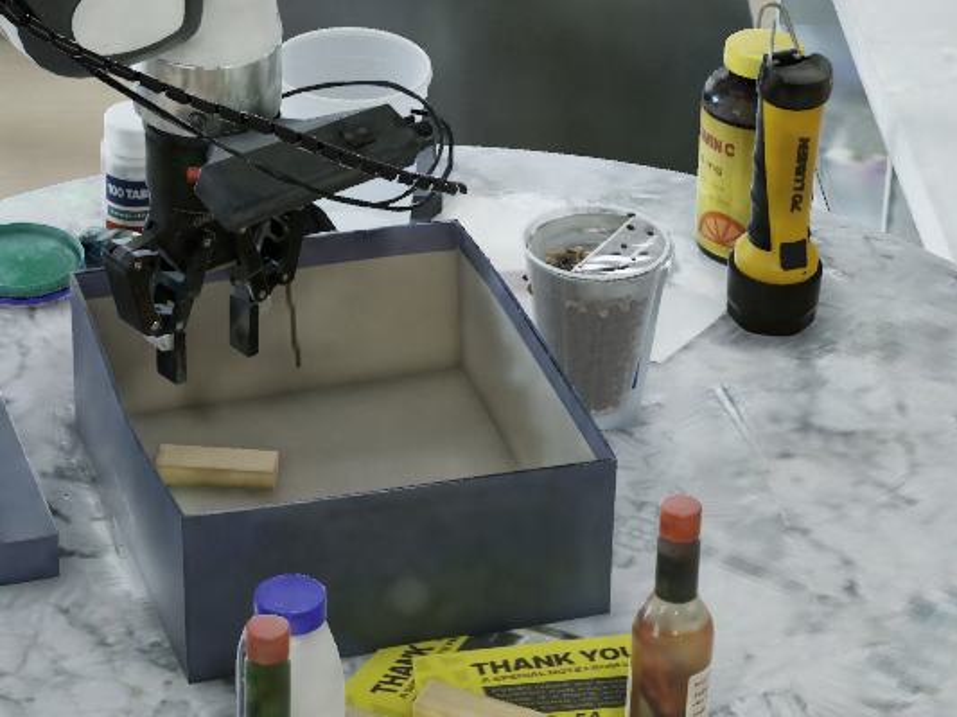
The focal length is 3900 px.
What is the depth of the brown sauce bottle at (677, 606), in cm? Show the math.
Real size ≈ 3.9 cm
Endpoints: (641, 604), (708, 609)
Size in pixels = √((708 − 641)² + (609 − 604)²) = 67 px
Depth = focal length × real size / size in pixels = 3900 × 3.9 / 67 = 227.0 cm
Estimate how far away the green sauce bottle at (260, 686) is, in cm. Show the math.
Real size ≈ 2.5 cm
Endpoints: (244, 686), (290, 686)
Size in pixels = 290 − 244 = 46 px
Depth = focal length × real size / size in pixels = 3900 × 2.5 / 46 = 212.0 cm
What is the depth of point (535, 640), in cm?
239.7
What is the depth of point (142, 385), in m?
2.582
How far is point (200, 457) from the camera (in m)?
2.525
